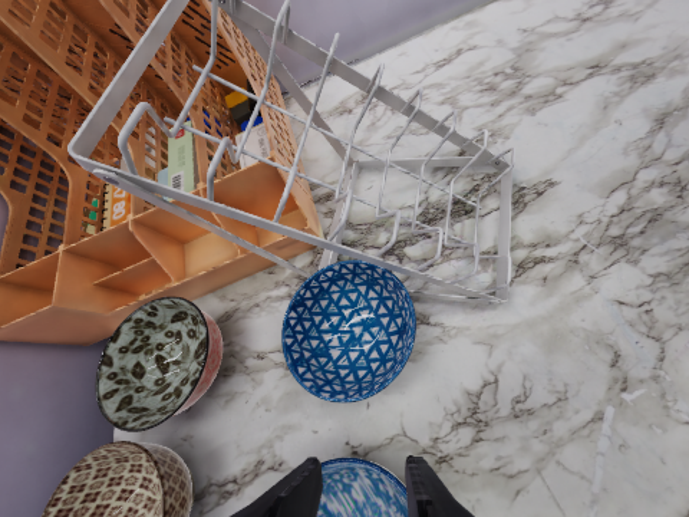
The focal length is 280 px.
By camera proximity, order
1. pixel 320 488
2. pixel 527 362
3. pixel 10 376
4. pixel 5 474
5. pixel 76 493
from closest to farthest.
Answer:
pixel 320 488 → pixel 527 362 → pixel 76 493 → pixel 5 474 → pixel 10 376

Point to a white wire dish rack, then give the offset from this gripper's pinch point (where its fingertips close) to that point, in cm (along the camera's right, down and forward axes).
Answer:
(150, 42), offset (-12.3, -20.2, 8.7)

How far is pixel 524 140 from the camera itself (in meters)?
0.297

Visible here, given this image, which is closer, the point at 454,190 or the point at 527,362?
the point at 527,362

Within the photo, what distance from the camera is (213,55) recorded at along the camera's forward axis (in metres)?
0.216

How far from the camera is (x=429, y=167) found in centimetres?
32.9

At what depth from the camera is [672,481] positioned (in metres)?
0.162

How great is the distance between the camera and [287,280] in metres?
0.342

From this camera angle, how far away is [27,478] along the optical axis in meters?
0.322

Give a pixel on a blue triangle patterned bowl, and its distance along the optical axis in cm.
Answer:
(369,310), 28.0 cm

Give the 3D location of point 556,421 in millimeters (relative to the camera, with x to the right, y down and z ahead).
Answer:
(177, 135, 201)

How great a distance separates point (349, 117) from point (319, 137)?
0.173 feet

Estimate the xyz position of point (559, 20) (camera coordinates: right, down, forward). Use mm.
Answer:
(306, -335, 341)

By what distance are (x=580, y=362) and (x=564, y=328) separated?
0.030 m

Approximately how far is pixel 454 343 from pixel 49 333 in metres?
0.425

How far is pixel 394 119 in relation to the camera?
376mm

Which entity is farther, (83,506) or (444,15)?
(444,15)

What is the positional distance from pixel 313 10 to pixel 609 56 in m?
0.404

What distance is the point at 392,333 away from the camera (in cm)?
25.9
